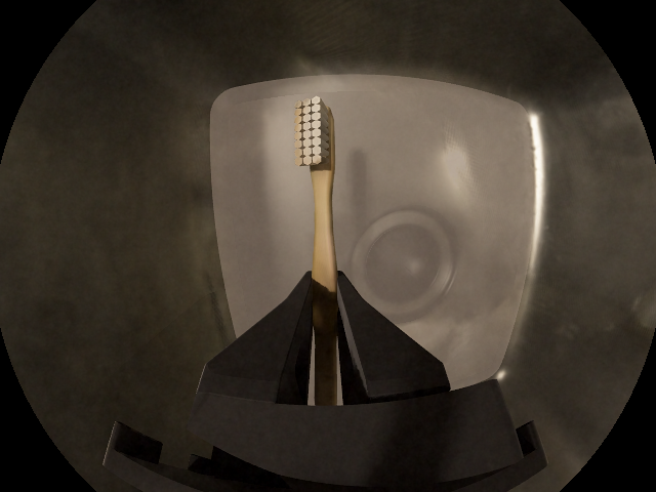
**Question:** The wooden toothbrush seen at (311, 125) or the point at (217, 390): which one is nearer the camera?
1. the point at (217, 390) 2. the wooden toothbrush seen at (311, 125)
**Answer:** 1. the point at (217, 390)

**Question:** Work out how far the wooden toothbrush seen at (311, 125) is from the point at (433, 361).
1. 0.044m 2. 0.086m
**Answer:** 2. 0.086m

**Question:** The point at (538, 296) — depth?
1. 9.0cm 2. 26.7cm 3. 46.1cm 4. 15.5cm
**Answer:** 4. 15.5cm

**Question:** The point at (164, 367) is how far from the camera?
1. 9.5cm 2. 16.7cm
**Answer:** 1. 9.5cm

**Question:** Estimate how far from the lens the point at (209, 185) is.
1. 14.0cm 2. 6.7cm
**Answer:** 1. 14.0cm

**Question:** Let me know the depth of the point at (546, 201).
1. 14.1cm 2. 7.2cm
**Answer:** 1. 14.1cm

